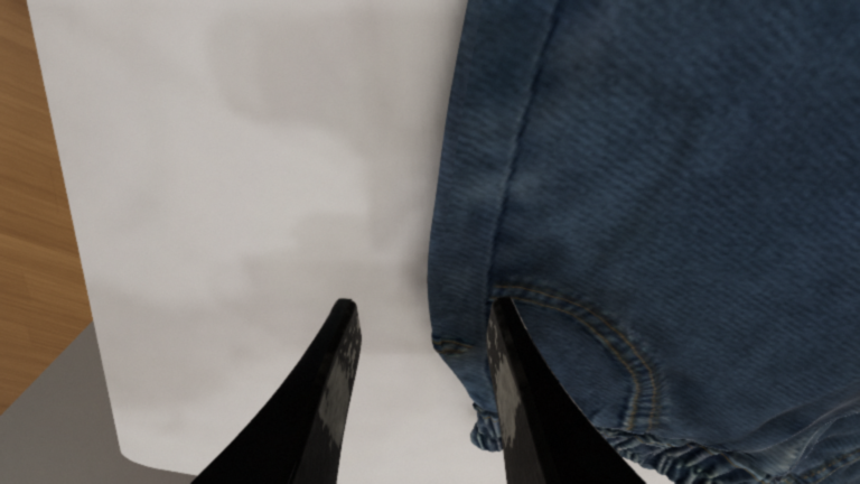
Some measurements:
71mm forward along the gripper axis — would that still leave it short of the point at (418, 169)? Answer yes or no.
No

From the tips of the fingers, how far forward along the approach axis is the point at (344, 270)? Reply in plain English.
31mm forward.

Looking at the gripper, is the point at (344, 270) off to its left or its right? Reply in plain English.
Easy: left.

